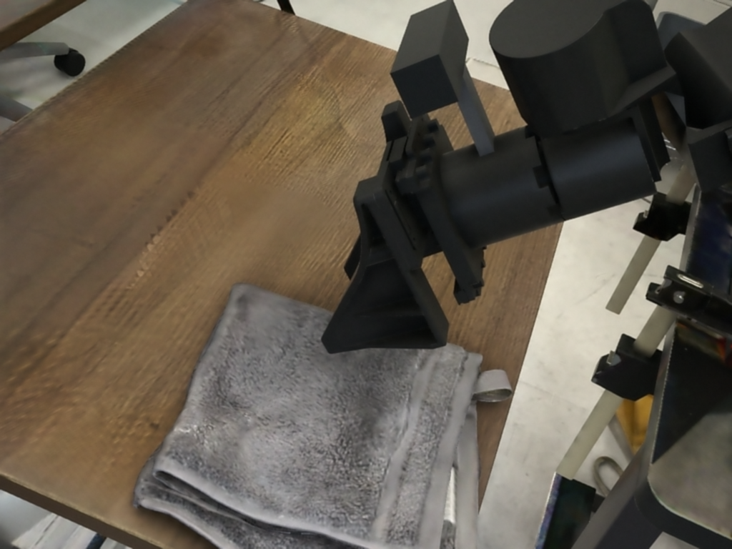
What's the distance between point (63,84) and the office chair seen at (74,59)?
approx. 6.4cm
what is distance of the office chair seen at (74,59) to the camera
approx. 200.5cm
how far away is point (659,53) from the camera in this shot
approx. 40.0cm
